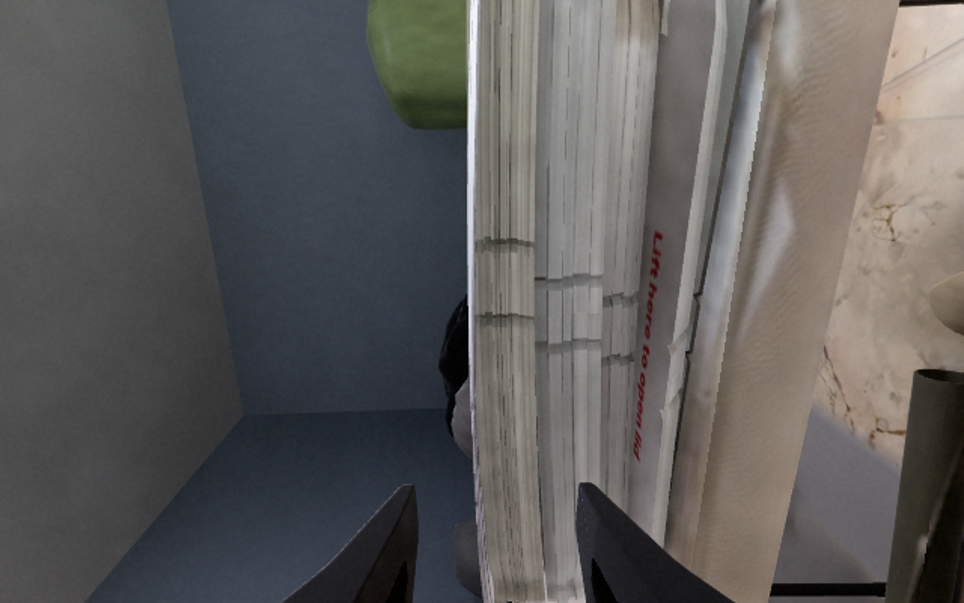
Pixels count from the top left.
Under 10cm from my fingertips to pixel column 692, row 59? no
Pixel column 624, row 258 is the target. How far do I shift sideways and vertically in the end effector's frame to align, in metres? 0.065 right / 0.019 up
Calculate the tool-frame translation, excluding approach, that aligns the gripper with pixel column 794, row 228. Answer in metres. 0.119 right / 0.042 up
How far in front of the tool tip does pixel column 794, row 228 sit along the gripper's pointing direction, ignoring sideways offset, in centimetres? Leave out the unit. 10.2
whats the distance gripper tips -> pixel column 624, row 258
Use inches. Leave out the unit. 6.1
